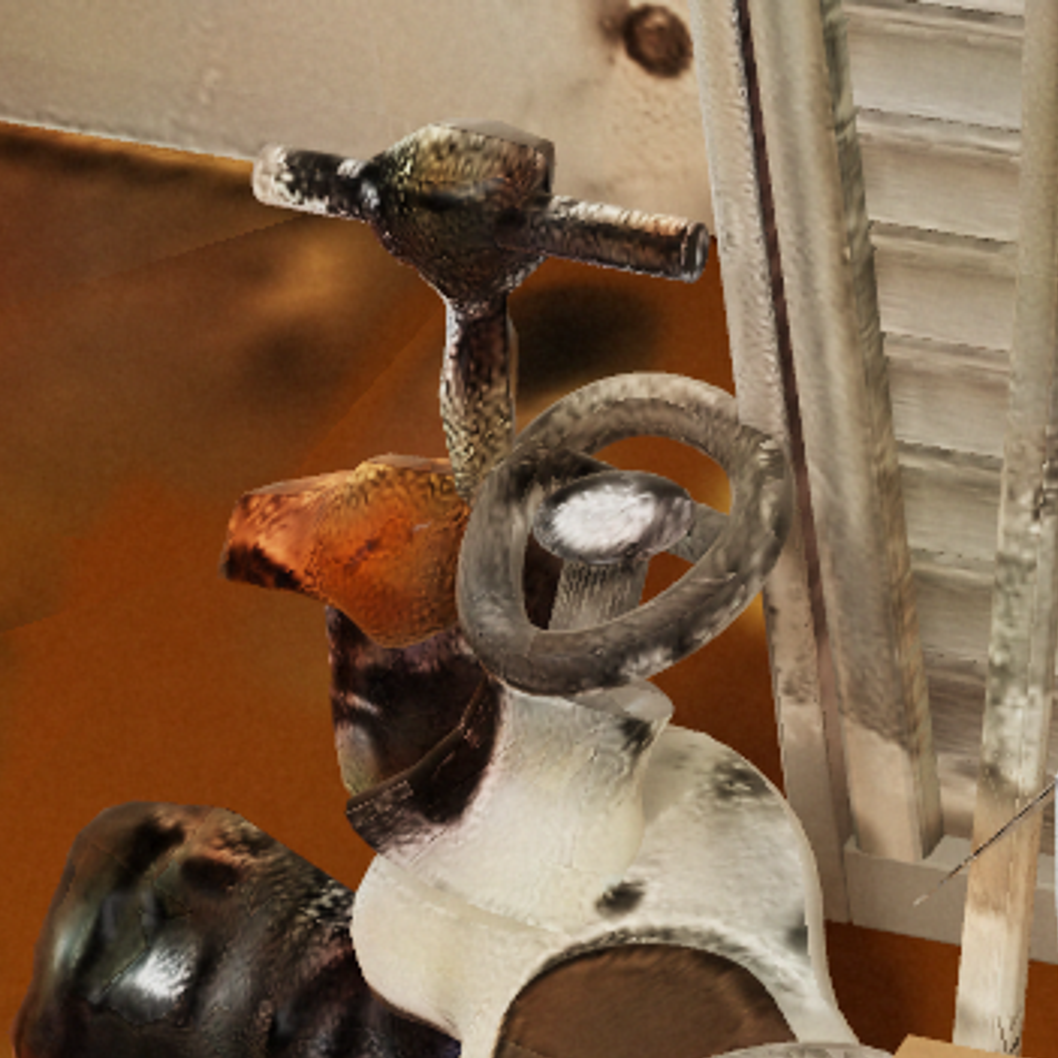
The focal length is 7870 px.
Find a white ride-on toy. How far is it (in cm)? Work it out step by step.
Pixel: (604, 896)
Edges: (352, 935), (819, 884)
Span in the image = sqrt((819 - 352)**2 + (935 - 884)**2) = 470 px
Real span ~ 22.4 cm
Distance from the camera = focal length * real span / span in the image = 7870 * 22.4 / 470 = 375.1 cm
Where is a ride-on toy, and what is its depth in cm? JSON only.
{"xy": [390, 682], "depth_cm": 391.8}
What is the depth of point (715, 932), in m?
3.729
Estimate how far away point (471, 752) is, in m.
3.761
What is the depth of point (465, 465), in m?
3.842
